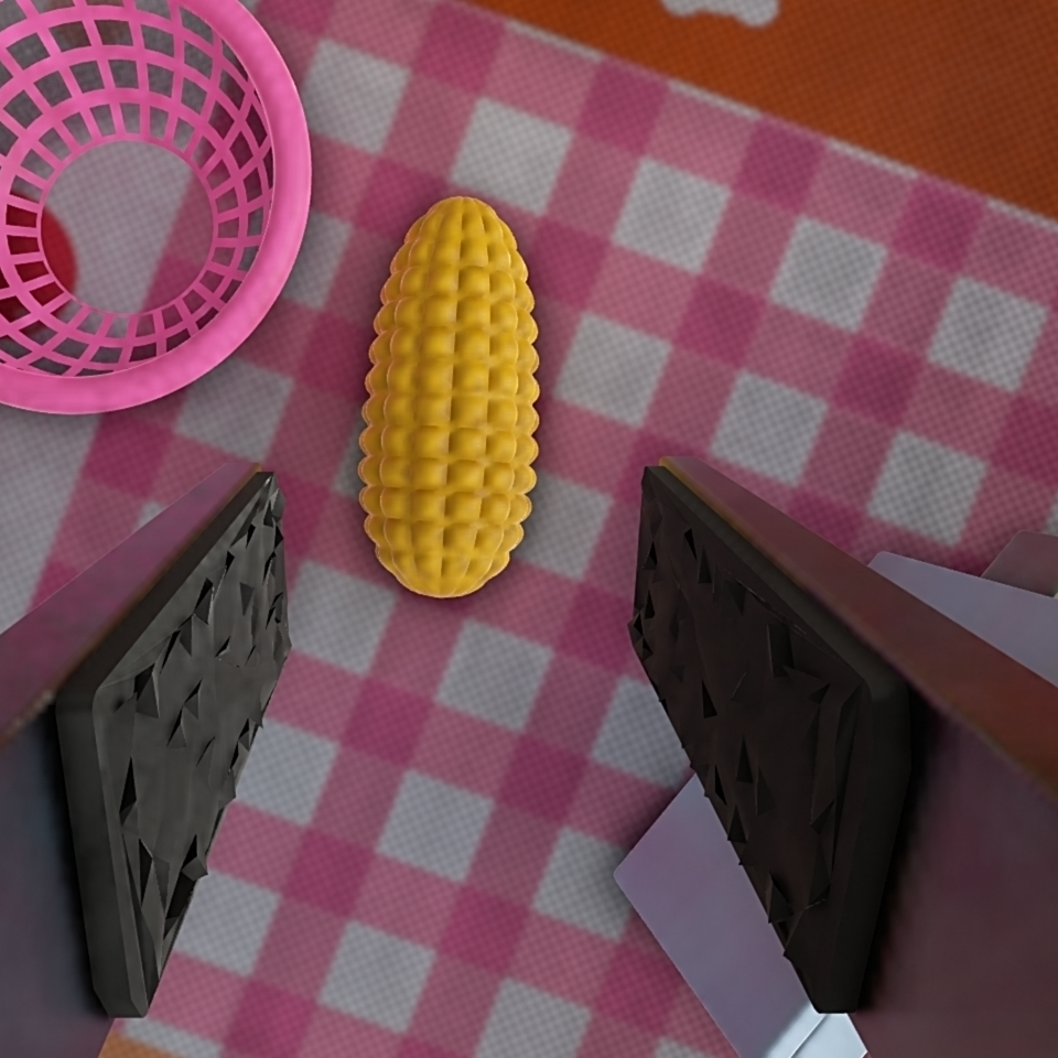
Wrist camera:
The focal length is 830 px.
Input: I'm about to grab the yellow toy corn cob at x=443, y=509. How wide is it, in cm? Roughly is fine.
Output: 3 cm.
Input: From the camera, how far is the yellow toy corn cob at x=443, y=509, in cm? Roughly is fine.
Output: 12 cm.
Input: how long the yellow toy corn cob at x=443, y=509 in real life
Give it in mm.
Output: 61 mm.
